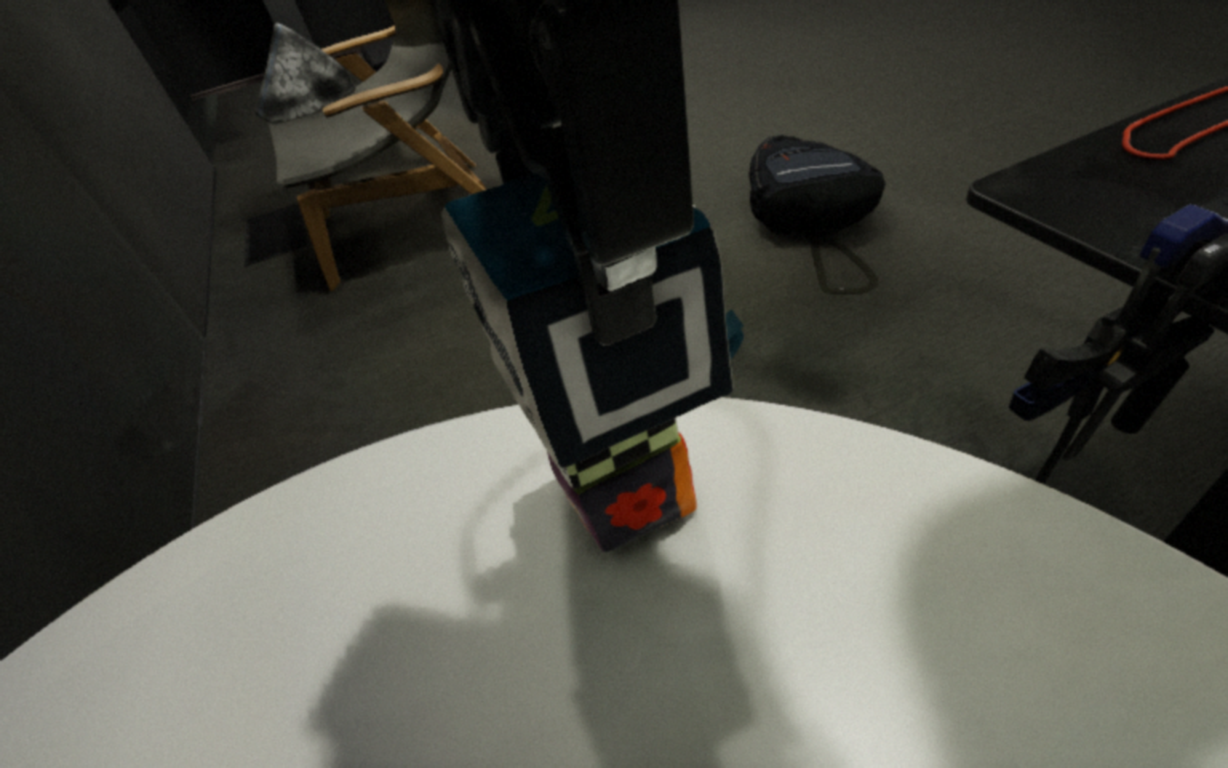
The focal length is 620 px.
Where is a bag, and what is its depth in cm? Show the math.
Pixel: (787, 197)
Opposite edges: (748, 176), (877, 205)
Size in the image = sqrt((877 - 748)^2 + (205 - 176)^2) = 132 px
Actual size: about 39.4 cm
Distance from the camera = focal length * actual size / size in the image = 620 * 39.4 / 132 = 185.1 cm
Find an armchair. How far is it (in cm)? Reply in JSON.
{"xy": [386, 106], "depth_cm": 184.8}
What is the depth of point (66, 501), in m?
1.105
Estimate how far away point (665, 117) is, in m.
0.138
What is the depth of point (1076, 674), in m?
0.333
